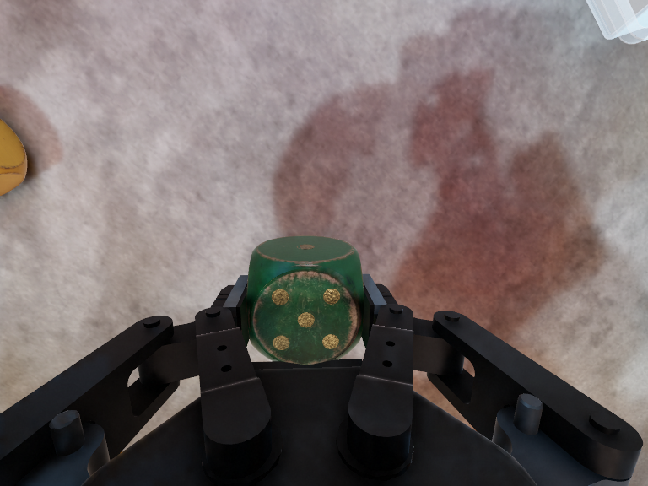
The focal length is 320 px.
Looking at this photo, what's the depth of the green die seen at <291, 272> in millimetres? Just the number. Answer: 126
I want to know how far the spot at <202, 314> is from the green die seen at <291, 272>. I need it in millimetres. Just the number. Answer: 36
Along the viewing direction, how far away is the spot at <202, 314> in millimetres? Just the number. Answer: 111
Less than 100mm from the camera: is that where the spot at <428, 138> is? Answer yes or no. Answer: no
